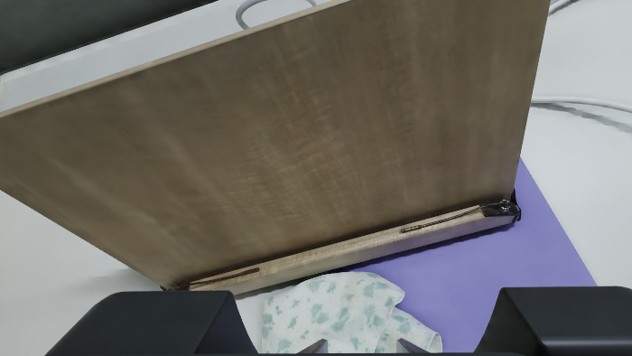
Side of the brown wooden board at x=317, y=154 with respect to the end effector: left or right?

Relative to my fingers, the brown wooden board is on my left.

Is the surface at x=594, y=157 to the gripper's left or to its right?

From the hand's current position, the surface at x=594, y=157 is to the right.

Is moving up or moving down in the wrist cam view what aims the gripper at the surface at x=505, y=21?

In this camera frame, the fingers aim at the surface at x=505, y=21 once they move up.

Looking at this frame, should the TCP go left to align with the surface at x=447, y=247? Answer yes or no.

no

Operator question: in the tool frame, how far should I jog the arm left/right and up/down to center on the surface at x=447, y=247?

The sideways and vertical offset from the gripper's axis to the surface at x=447, y=247 is 10.2 cm right and 8.7 cm down.

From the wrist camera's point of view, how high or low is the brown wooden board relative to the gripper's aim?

The up/down move of the end effector in its own frame that lines it up with the brown wooden board is 4.4 cm up.

